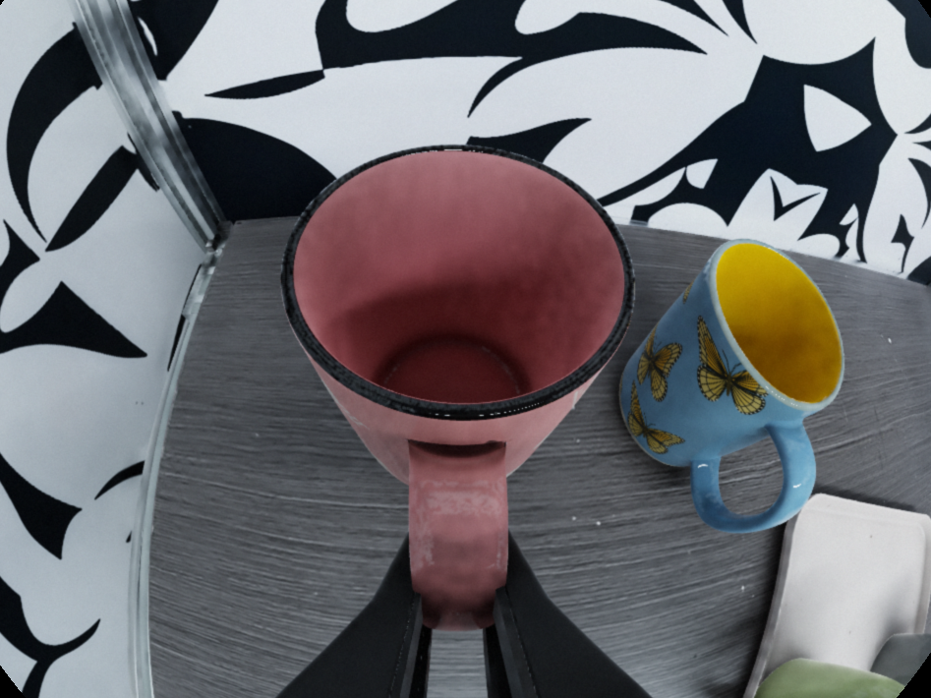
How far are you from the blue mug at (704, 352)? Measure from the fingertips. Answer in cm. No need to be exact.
It measures 12 centimeters.
